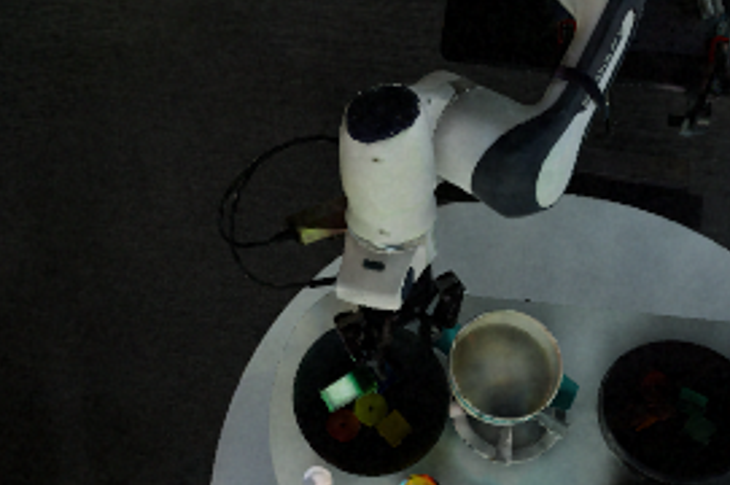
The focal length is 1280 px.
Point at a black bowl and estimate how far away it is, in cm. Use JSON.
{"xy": [370, 459], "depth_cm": 143.0}
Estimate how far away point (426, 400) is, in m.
1.445
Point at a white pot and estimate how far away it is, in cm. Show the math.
Position in the image: (513, 381)
Endpoints: (485, 312), (527, 420)
Size in pixels = √((527 - 485)² + (420 - 312)²) = 116 px
Real size ≈ 12.7 cm
Distance from the camera = focal length × real size / size in pixels = 1280 × 12.7 / 116 = 140.1 cm
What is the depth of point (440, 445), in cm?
146.8
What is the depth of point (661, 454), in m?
1.454
